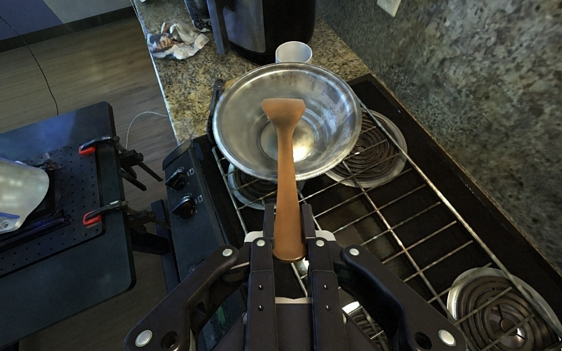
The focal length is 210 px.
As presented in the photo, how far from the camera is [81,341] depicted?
110.0 cm

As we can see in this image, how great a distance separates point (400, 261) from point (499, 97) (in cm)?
35.3

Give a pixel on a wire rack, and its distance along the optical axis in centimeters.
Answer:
[427,283], 38.1 centimeters

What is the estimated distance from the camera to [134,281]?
47.6 centimetres

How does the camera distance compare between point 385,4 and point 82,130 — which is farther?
point 82,130

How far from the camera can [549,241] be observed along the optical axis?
408mm

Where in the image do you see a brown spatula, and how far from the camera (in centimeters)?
[286,239], 14.2 centimeters

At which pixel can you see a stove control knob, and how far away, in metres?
[181,181], 0.511 metres

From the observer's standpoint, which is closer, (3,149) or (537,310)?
(537,310)

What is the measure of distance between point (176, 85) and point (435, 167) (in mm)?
744

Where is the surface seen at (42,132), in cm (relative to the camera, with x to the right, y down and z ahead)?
(-72.5, -13.1, 64.9)

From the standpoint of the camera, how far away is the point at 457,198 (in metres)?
0.46

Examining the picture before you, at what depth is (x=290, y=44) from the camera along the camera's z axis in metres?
0.54

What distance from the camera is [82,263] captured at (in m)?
0.48

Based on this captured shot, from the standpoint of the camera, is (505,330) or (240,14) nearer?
(505,330)

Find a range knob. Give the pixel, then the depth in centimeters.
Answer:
(184, 208), 47.6 centimeters

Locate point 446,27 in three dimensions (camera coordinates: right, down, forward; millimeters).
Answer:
(329, -295, 425)

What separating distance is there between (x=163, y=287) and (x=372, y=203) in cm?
127.1

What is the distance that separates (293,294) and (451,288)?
0.907ft

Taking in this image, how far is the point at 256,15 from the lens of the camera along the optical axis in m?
0.54

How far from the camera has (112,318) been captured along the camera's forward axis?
44.83 inches
